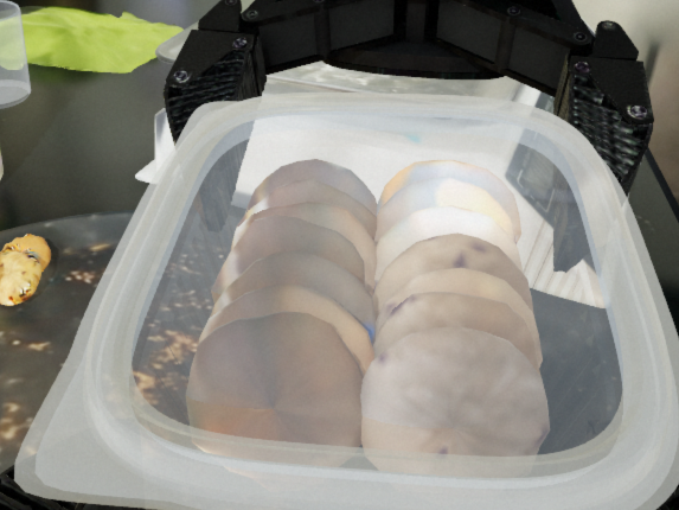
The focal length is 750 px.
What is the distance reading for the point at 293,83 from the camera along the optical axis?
0.472 m

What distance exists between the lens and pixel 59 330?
17.88 inches

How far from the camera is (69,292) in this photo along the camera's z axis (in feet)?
1.585

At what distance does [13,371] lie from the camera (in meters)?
0.426

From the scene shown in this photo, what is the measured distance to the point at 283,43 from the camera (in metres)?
0.283

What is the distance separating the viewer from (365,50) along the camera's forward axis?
0.982 feet

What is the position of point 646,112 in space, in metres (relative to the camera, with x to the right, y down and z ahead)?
(0.097, -0.045, 0.236)

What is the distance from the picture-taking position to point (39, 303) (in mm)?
474

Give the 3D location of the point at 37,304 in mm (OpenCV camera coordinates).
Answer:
(-192, 31, 473)

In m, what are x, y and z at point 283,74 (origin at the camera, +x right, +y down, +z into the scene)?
(-0.040, -0.128, 0.523)

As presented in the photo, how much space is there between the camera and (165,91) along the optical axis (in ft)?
0.818

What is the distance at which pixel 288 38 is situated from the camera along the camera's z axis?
0.282 m
